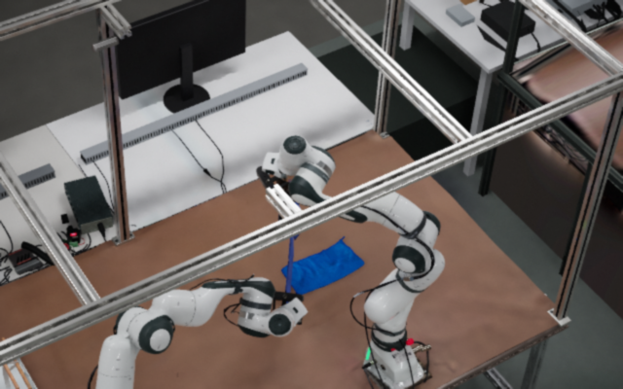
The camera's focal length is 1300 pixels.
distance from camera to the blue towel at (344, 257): 16 feet
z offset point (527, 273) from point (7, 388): 5 feet
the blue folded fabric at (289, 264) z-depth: 14 feet
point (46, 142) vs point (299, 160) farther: Point (46, 142)
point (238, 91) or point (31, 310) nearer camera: Point (31, 310)
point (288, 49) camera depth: 19 feet
